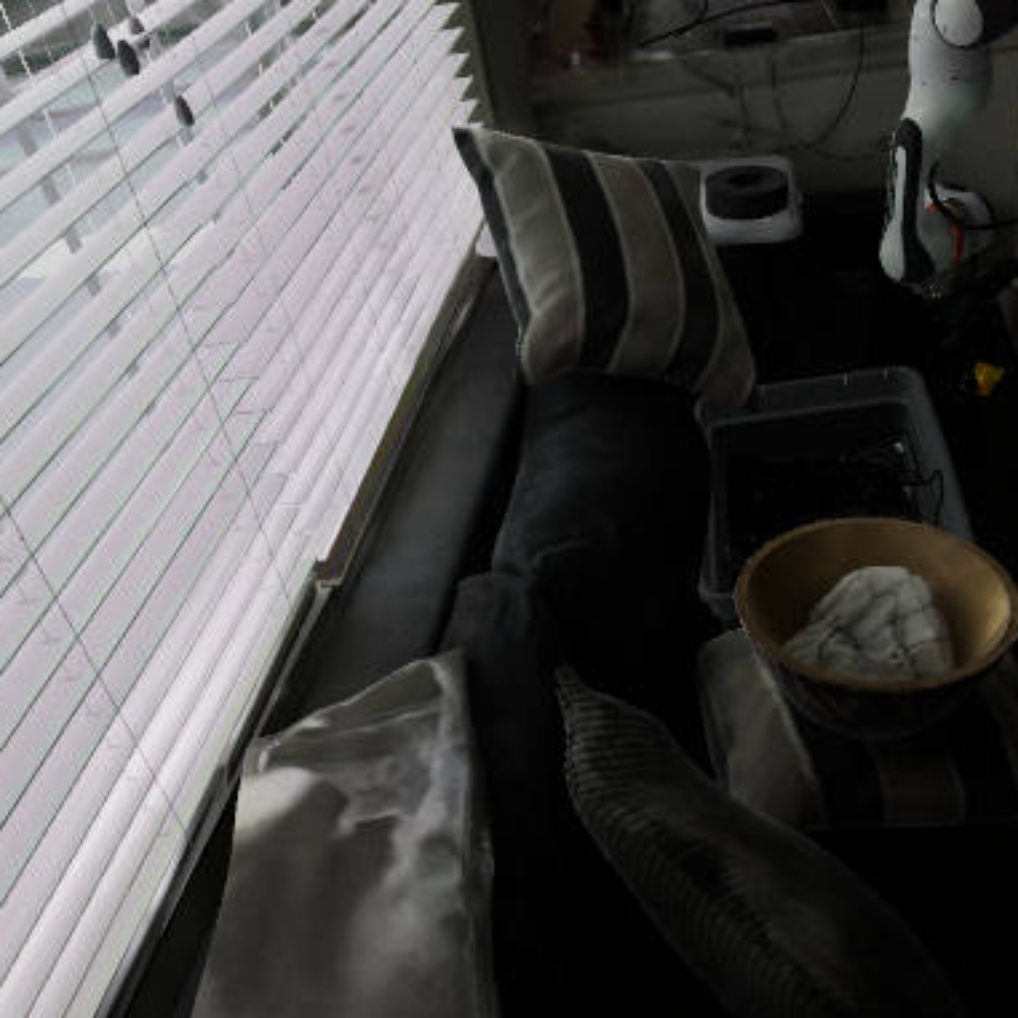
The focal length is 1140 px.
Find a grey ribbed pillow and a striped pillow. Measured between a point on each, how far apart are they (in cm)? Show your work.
Grey ribbed pillow: at (738, 883), depth ≈ 95.2 cm
Striped pillow: at (578, 263), depth ≈ 165.5 cm
Gap in the image plane ≈ 72.7 cm
Depth gap = 165.5 − 95.2 = 70.3 cm
Total distance = √(gap in the image plane² + depth gap²) = √(72.7² + 70.3²) = 101.1 cm
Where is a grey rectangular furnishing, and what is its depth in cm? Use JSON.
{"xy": [388, 965], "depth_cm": 90.3}
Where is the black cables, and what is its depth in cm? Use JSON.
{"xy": [867, 487], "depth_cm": 183.9}
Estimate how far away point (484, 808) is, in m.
1.09
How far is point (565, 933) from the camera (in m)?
1.12
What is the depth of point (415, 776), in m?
1.06
